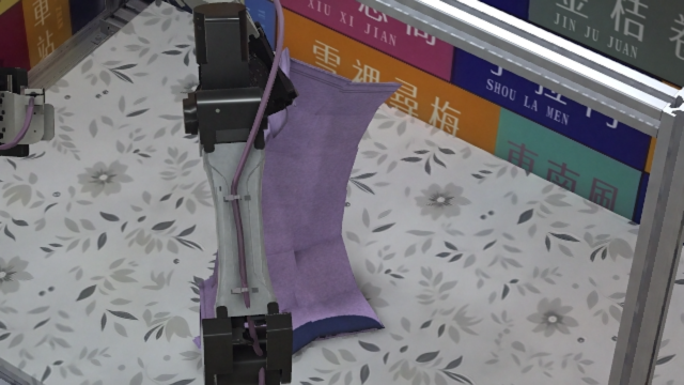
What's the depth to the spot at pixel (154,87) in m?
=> 2.78 m
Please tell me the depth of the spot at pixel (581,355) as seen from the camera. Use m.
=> 2.43 m
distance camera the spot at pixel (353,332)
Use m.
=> 2.44 m
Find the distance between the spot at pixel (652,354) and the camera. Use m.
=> 1.60 m
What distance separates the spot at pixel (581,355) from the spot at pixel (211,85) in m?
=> 0.74 m
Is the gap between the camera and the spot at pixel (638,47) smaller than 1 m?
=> no
